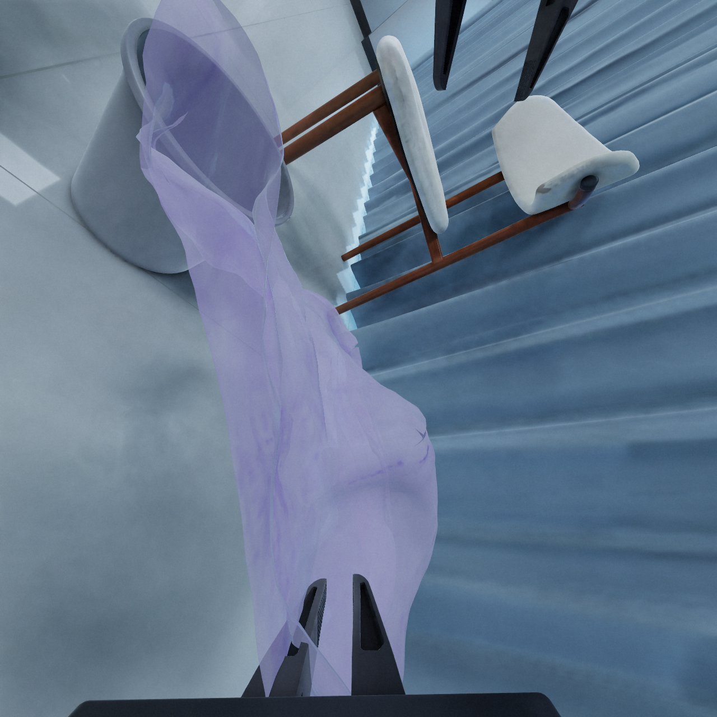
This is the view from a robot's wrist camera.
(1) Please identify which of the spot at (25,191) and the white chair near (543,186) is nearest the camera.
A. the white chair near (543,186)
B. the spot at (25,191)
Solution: B.
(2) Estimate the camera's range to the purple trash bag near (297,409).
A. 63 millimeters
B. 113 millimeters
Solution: B.
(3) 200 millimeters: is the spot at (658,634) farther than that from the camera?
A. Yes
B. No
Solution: A.
